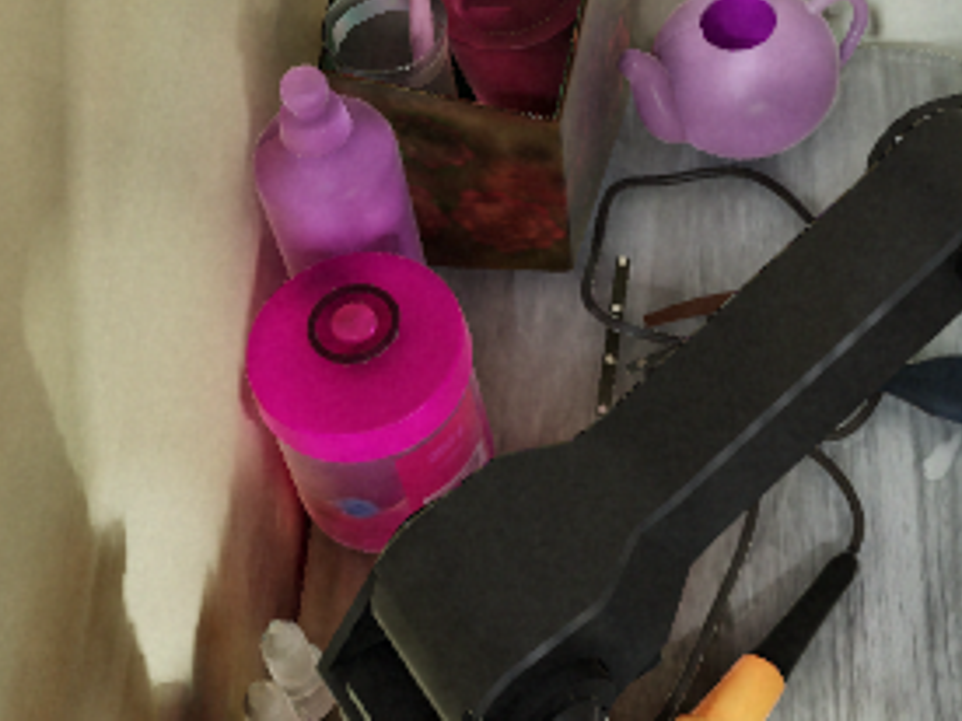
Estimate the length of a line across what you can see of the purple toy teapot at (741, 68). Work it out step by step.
True span ≈ 10.3 cm
Opposite edges: (619, 60), (839, 76)
Apparent span = √((839 − 619)² + (76 − 60)²) = 221 px
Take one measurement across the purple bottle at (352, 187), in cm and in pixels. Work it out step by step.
True span ≈ 6.0 cm
Opposite edges: (266, 207), (404, 175)
Apparent span = √((404 − 266)² + (207 − 175)²) = 142 px
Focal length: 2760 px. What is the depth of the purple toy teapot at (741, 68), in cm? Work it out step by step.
Depth = focal length × true span ÷ apparent span = 2760 × 10.3 ÷ 221 = 128.6 cm
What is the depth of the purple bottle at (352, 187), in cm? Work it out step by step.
Depth = focal length × true span ÷ apparent span = 2760 × 6.0 ÷ 142 = 116.6 cm
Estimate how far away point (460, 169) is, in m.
1.218
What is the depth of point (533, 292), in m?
1.267
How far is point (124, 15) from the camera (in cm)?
100.1
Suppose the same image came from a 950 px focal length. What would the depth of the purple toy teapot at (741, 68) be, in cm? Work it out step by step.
Depth = focal length × true span ÷ apparent span = 950 × 10.3 ÷ 221 = 44.3 cm
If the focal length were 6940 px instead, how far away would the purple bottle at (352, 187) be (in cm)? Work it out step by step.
Depth = focal length × true span ÷ apparent span = 6940 × 6.0 ÷ 142 = 293.2 cm
